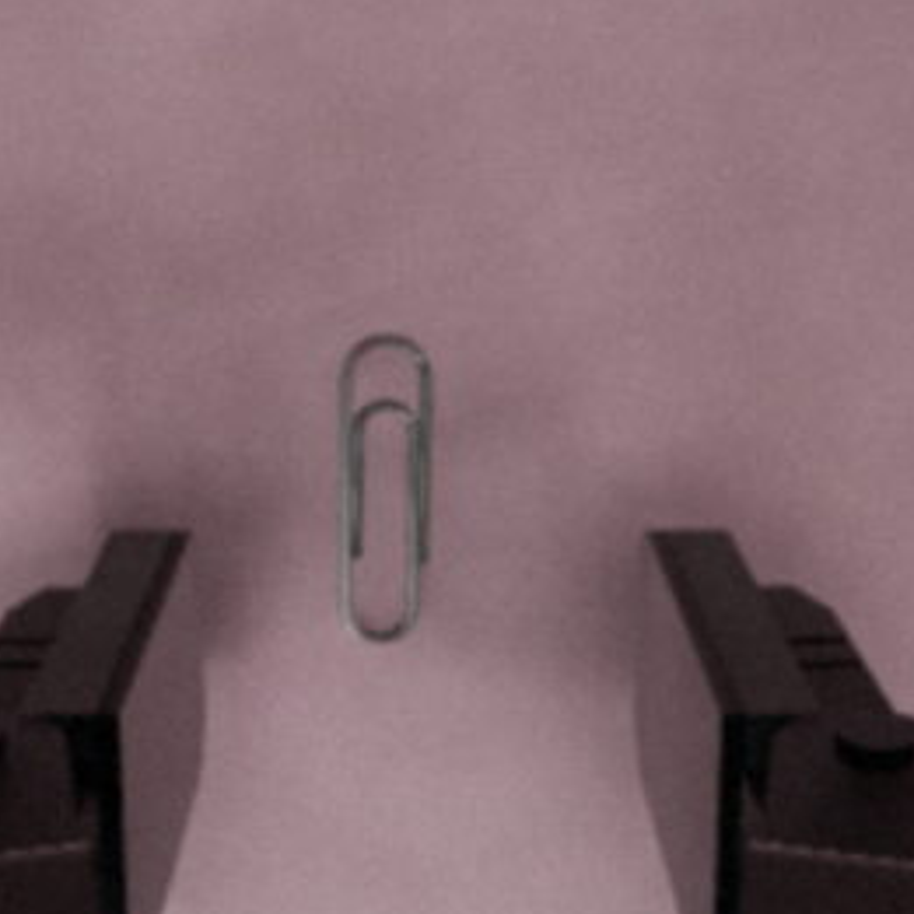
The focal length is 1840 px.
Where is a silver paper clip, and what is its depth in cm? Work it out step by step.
Location: (418, 442)
Edge pixels: (385, 333), (385, 643)
Span in pixels = 643 − 333 = 310 px
True span ≈ 2.8 cm
Depth = focal length × true span / span in pixels = 1840 × 2.8 / 310 = 16.6 cm
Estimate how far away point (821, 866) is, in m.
0.088
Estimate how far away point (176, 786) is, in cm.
14.1
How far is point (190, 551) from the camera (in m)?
0.148
